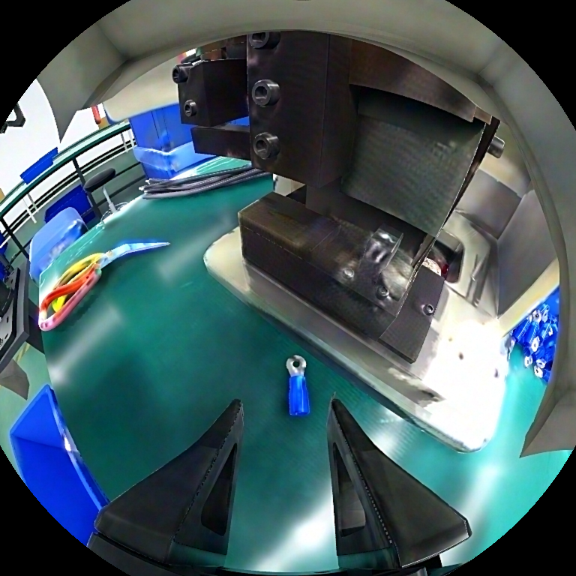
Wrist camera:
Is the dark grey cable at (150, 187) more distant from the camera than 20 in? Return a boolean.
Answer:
false
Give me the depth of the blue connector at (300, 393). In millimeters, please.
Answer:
It's roughly 129 mm from the lens.
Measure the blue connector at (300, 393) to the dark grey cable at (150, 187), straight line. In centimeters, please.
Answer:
That's roughly 36 cm.
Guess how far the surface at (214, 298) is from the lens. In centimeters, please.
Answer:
That's 19 cm.
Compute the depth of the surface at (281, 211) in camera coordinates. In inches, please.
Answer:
Around 5 in.
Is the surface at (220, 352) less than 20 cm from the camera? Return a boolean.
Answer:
true
